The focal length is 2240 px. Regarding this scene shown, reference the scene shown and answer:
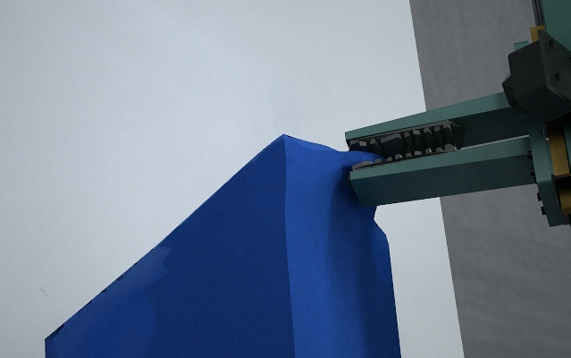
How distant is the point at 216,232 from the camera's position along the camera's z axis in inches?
37.14

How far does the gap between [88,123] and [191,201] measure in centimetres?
9.2

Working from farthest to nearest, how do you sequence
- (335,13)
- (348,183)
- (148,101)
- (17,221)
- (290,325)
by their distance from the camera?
(335,13) → (148,101) → (17,221) → (348,183) → (290,325)

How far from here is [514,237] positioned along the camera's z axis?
2.89 meters

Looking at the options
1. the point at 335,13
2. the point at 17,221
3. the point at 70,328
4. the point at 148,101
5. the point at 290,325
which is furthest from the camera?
the point at 335,13

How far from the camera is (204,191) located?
1598 millimetres

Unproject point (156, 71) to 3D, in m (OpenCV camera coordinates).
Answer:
(-0.094, -0.078, 1.628)

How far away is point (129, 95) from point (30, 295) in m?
0.20

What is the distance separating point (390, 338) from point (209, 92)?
708mm

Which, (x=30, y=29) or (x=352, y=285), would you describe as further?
(x=30, y=29)

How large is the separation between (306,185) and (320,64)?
81.9 cm

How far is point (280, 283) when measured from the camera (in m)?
0.89

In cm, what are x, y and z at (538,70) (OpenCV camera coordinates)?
(9.9, -4.3, 87.9)

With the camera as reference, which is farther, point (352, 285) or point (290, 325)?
point (352, 285)

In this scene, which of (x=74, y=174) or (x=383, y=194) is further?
(x=74, y=174)

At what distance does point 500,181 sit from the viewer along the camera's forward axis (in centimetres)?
92.5

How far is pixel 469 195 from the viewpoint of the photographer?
9.465 ft

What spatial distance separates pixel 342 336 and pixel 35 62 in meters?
0.70

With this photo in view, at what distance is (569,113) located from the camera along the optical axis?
2.955 feet

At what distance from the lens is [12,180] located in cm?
150.6

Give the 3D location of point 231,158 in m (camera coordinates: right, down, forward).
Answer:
(-0.039, -0.015, 1.629)

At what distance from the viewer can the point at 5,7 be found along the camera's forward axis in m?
1.58

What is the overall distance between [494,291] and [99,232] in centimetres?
136.1
